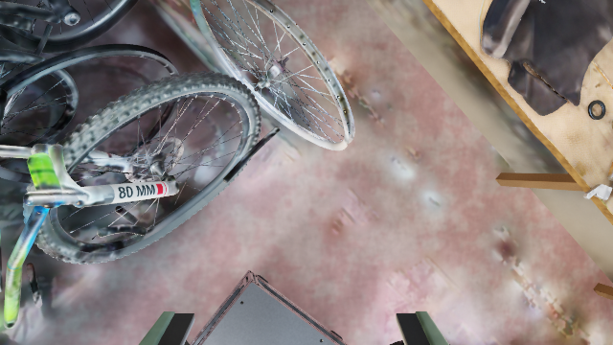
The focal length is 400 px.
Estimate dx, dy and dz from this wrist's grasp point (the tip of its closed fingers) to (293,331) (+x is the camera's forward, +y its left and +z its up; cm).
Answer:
(93.8, 3.2, -38.2)

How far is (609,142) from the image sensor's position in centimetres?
61.6

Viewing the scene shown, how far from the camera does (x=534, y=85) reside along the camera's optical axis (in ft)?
1.914

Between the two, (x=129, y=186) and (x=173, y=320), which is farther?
(x=129, y=186)

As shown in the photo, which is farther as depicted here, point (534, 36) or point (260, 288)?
point (260, 288)

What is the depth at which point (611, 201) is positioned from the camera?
61.8 centimetres

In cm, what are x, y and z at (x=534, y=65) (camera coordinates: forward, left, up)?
(58.2, -33.6, 15.7)

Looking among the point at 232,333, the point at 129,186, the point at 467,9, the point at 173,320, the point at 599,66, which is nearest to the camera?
the point at 173,320

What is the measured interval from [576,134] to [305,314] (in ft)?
2.899

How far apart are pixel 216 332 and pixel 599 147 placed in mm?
951

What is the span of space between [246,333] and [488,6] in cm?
94.9

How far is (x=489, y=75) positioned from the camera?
0.582 metres

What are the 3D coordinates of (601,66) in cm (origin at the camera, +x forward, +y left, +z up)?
(61.2, -45.7, 16.4)

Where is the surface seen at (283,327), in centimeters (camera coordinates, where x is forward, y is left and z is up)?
(109.8, 6.5, -43.0)

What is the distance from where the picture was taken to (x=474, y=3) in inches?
22.38

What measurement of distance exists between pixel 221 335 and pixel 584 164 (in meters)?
0.919

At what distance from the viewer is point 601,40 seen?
602 millimetres

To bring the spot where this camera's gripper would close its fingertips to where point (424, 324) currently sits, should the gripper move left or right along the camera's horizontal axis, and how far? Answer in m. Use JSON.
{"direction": "right", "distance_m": 0.047}

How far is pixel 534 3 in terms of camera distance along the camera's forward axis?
1.890 ft

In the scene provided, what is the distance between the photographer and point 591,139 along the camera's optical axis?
61.0cm

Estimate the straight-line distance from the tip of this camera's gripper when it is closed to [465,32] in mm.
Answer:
531

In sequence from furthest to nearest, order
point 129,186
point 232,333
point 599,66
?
point 232,333
point 129,186
point 599,66

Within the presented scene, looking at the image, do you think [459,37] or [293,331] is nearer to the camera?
[459,37]

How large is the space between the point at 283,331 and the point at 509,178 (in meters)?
1.058

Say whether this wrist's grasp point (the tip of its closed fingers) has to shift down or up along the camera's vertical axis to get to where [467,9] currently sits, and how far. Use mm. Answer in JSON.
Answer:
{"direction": "up", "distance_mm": 294}

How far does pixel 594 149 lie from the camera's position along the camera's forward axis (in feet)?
2.005

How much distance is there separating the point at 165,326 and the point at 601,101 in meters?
0.713
